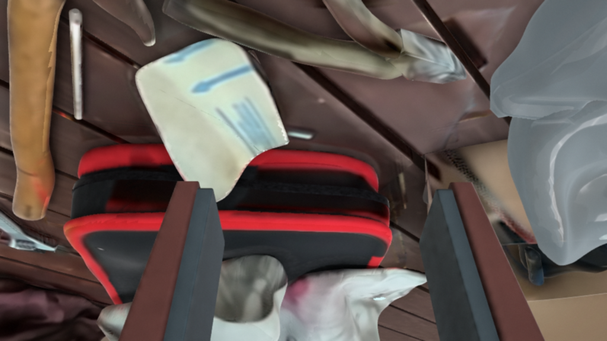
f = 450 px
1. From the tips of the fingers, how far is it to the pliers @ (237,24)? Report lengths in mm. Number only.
139
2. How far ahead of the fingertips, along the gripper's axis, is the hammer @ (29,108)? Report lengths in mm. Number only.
143
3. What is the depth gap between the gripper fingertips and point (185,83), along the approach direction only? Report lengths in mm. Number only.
152
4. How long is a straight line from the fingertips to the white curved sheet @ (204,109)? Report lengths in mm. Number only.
188
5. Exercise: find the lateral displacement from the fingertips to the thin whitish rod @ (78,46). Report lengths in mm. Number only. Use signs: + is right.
-122
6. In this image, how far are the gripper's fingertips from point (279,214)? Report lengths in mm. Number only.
192
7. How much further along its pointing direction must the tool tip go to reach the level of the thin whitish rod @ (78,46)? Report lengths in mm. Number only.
148
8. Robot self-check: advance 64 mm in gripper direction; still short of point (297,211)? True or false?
True
